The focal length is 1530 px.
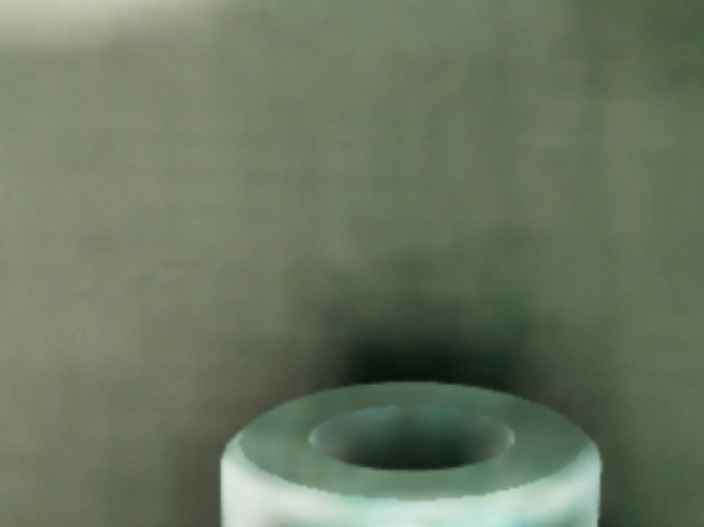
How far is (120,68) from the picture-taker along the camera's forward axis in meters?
0.10

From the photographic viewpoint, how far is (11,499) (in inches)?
4.41

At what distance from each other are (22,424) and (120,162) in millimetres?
21

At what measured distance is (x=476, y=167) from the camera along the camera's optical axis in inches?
4.09

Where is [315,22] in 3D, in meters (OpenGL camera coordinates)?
(-0.002, 0.016, -0.102)

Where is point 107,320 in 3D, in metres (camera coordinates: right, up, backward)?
(-0.017, -0.004, -0.108)

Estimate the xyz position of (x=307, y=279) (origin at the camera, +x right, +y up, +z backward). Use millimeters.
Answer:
(-3, -1, -107)

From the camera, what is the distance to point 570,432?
8.8 centimetres

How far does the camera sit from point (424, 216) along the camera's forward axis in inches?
4.13

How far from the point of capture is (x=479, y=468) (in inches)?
3.26

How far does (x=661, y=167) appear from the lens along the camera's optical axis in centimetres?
10.3

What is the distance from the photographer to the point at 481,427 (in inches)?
3.60

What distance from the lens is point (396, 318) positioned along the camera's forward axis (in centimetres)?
10.7
